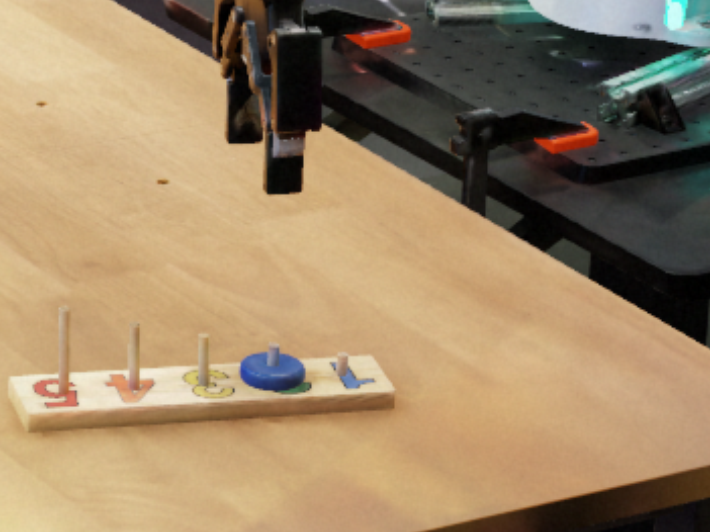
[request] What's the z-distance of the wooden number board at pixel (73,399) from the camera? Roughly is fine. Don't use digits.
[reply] nine feet
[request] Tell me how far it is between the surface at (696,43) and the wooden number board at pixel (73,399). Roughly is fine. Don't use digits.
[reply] two feet
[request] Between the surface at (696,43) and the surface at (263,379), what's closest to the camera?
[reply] the surface at (263,379)
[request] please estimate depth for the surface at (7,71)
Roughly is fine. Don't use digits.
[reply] eleven feet
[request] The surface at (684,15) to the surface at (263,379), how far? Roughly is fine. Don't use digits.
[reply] two feet
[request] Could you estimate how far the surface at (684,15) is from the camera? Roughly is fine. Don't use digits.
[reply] eleven feet
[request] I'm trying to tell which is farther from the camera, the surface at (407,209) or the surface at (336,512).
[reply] the surface at (407,209)
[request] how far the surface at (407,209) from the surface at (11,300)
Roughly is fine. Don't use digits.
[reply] one foot
